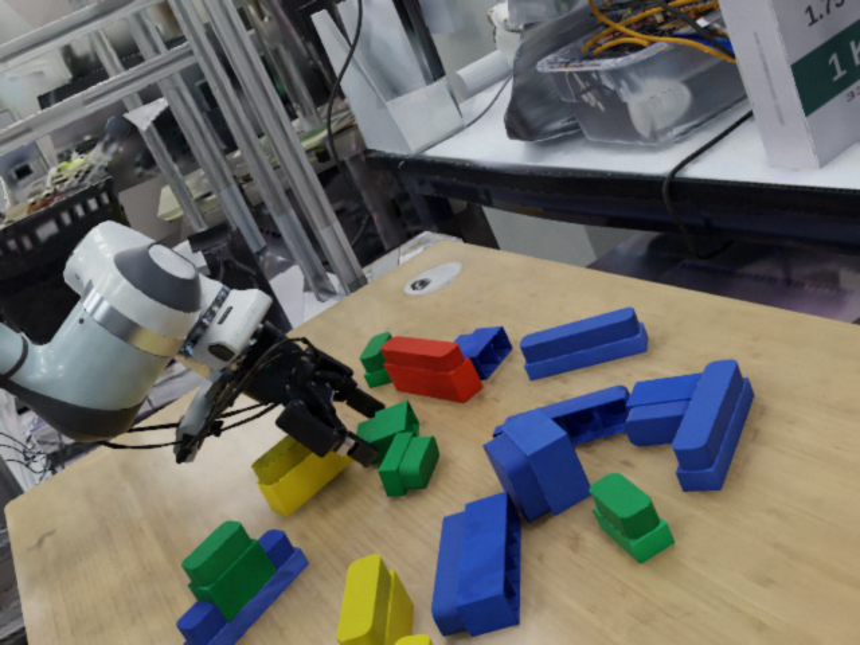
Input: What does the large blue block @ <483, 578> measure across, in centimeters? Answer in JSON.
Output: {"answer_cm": 6.5}
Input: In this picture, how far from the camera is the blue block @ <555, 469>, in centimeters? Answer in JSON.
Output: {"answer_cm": 80.7}
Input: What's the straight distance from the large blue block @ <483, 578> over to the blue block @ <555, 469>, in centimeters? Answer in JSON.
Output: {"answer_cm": 11.8}
